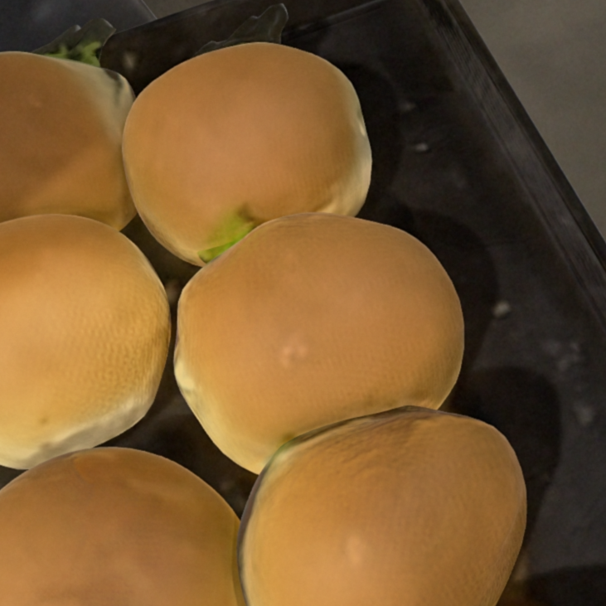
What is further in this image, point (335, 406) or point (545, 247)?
point (545, 247)

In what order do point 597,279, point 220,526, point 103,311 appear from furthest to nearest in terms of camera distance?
point 597,279 → point 103,311 → point 220,526

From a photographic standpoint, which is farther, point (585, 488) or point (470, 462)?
point (585, 488)

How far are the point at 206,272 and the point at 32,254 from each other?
0.170 feet

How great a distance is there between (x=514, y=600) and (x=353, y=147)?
0.149 m

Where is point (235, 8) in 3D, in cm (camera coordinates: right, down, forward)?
(-2.7, -11.5, 36.2)

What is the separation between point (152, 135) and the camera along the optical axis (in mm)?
298

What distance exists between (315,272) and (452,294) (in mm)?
45

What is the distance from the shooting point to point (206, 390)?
0.851 ft

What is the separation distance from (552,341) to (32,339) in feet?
0.532

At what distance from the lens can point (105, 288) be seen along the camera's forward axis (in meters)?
0.274

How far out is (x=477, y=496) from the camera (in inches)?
8.70

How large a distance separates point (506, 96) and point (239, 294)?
0.425 feet

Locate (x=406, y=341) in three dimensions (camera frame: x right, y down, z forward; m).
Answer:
(0.029, 0.011, 0.254)

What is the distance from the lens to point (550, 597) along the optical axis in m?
0.263

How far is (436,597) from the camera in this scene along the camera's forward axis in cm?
21.8

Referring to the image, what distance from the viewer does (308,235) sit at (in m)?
0.255

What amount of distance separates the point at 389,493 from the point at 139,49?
223 mm

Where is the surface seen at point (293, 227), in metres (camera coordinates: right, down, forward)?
(-0.003, -0.021, 0.258)

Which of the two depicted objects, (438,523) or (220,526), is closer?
(438,523)

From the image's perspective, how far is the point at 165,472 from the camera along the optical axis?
25.5cm

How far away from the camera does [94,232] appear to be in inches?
11.42

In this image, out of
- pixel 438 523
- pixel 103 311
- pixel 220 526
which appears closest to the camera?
pixel 438 523
